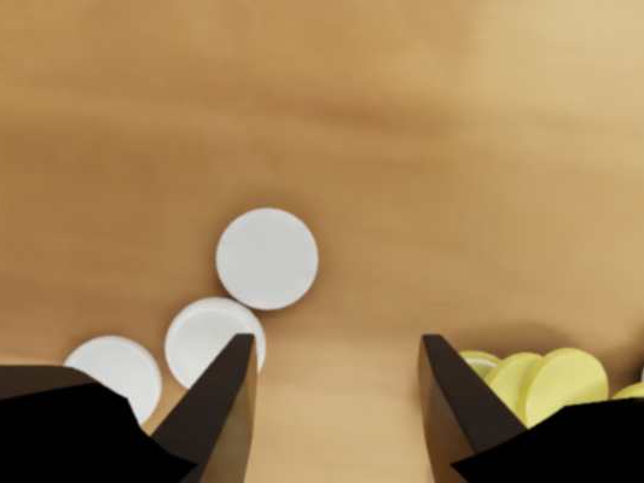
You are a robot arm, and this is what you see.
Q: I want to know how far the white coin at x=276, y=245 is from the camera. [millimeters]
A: 168mm.
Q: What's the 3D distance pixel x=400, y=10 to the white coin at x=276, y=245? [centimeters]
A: 7.3cm.
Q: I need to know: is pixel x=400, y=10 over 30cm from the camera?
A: No.
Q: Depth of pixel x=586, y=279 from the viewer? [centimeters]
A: 17.5cm.
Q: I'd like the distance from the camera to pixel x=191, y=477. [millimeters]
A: 86mm.
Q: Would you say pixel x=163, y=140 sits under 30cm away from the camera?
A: Yes.
